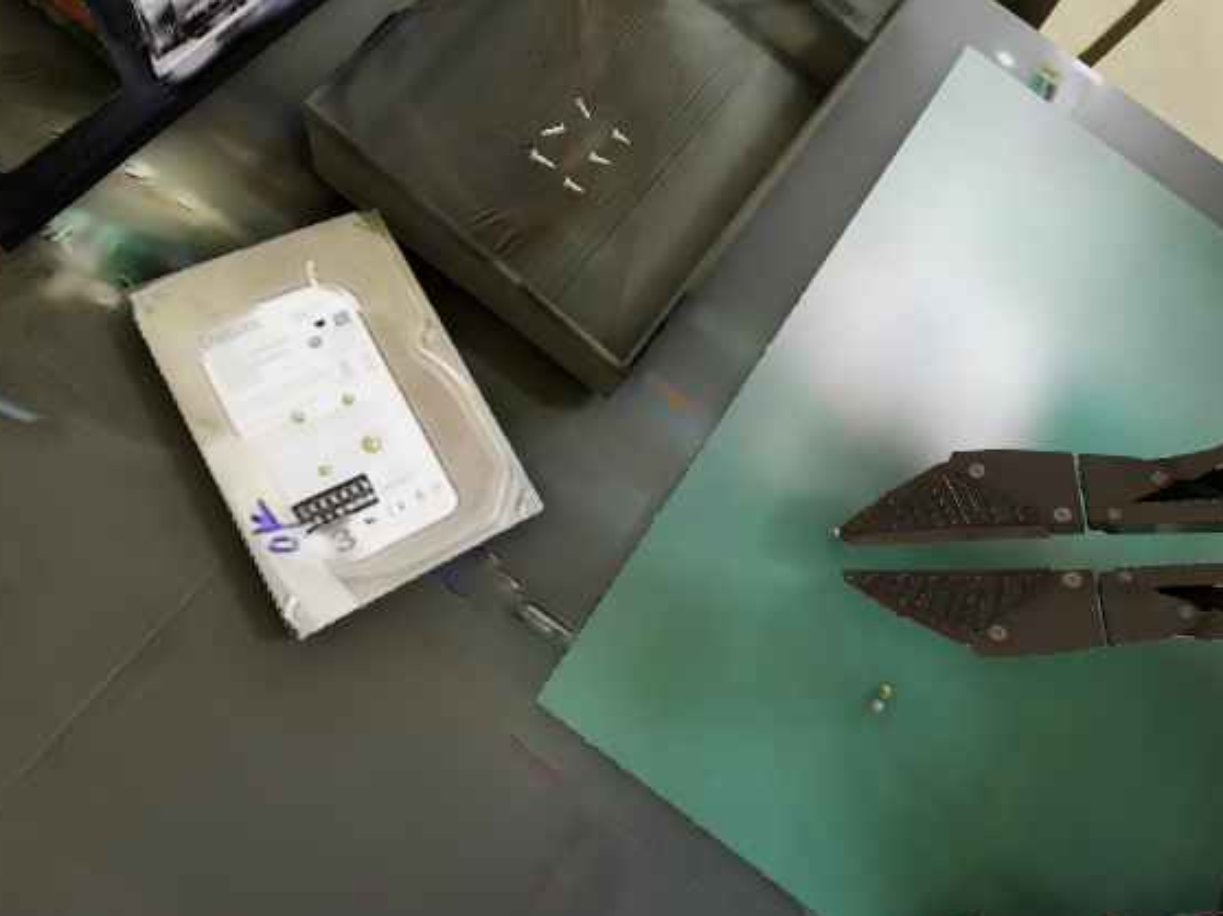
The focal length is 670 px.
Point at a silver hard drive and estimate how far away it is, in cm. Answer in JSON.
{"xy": [347, 283], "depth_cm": 25.8}
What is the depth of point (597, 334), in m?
0.291
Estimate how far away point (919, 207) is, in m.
0.354
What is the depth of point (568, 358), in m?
0.271
